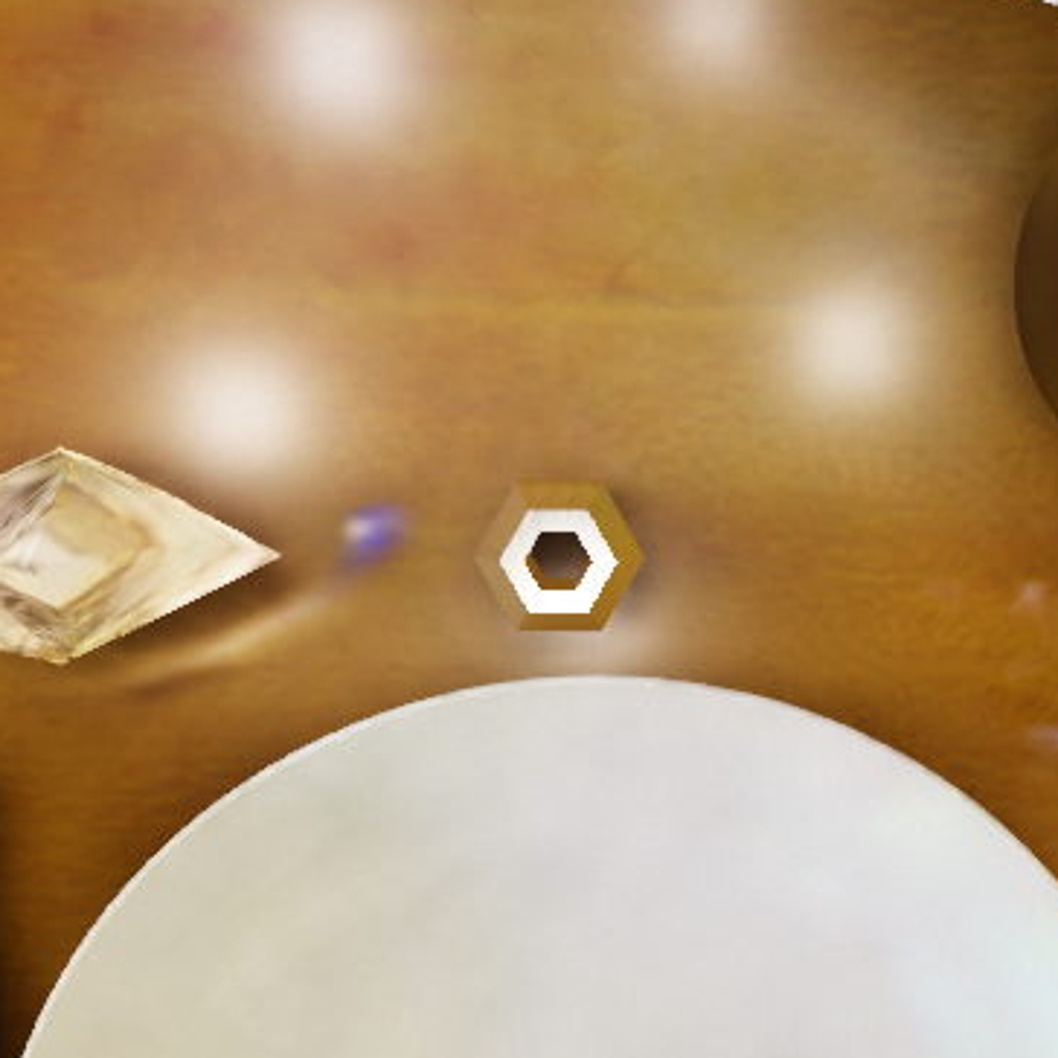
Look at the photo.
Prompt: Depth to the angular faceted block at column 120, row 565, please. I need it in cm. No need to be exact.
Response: 30 cm

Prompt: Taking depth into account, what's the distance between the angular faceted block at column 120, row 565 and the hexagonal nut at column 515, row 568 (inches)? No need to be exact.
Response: 3 in

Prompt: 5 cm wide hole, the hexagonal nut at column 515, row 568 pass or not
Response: Yes

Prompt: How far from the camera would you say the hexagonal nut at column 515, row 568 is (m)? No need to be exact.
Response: 0.29 m

